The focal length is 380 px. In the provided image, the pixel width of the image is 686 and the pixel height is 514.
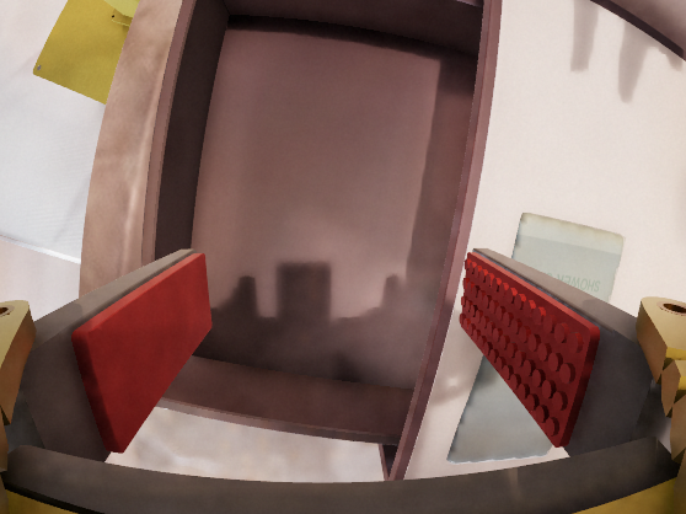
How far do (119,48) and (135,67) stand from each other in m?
0.569

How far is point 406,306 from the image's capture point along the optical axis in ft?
0.735

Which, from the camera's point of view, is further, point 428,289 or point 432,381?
point 428,289

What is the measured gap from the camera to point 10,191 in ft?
2.940

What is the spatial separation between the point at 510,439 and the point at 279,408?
0.383 feet

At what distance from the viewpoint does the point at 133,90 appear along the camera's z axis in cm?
21.0

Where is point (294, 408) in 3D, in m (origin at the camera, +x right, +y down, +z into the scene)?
(-0.026, 0.079, 0.189)

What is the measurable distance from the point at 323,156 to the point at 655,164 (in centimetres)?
17.1

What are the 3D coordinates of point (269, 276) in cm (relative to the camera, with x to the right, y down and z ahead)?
(-4.2, 1.1, 21.8)

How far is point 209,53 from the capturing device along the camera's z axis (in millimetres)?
177

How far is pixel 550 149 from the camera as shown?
131 mm

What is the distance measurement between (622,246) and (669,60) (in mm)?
101

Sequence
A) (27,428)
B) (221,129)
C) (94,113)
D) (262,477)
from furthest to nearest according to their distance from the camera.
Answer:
(94,113)
(262,477)
(221,129)
(27,428)

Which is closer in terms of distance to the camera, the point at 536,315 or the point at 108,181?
the point at 536,315

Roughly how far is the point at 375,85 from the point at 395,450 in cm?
20.3

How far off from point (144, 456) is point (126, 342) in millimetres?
276

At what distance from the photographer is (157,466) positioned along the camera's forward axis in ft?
0.815

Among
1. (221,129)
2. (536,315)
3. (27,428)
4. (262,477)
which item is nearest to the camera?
(27,428)

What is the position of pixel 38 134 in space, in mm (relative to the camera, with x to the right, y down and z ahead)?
(-917, -395, 872)

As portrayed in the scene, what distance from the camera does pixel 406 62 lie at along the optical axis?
0.198 meters

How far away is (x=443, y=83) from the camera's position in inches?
7.91

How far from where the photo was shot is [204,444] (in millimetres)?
253

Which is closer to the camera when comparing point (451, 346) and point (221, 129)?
point (451, 346)
